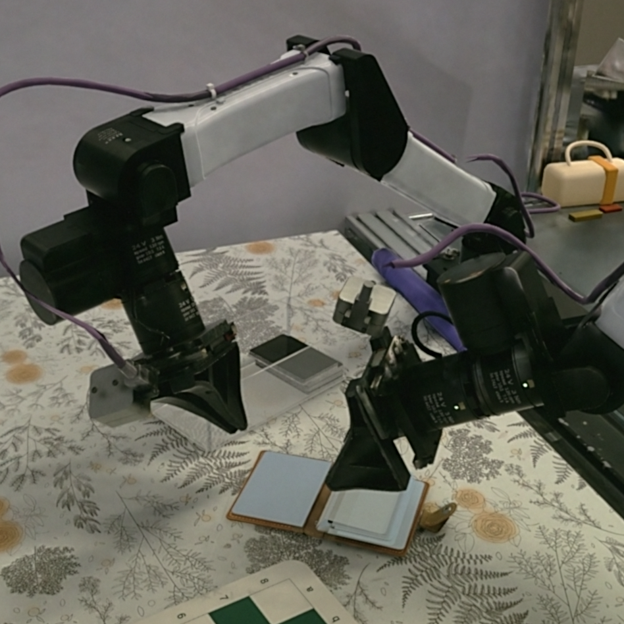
Identify the one closer to the camera: the surface at (2, 13) or the surface at (77, 545).
=> the surface at (77, 545)
Need to know the nearer one: the surface at (500, 23) or the surface at (239, 537).
=> the surface at (239, 537)
Is it the surface at (222, 50) or the surface at (194, 476) that's farther from the camera?
=> the surface at (222, 50)
How much distance lies between the surface at (239, 537) and the card holder at (296, 496), point to point (millimetres)?
=> around 70 millimetres
depth of the card holder at (296, 496)
I need it in millimetres.
=> around 885 millimetres
distance camera the surface at (557, 463)
I need it in millimetres.
=> around 945 millimetres
Give an estimate of the distance between the surface at (194, 476) and the surface at (557, 463). I need it in millimetres.
=> around 348 millimetres
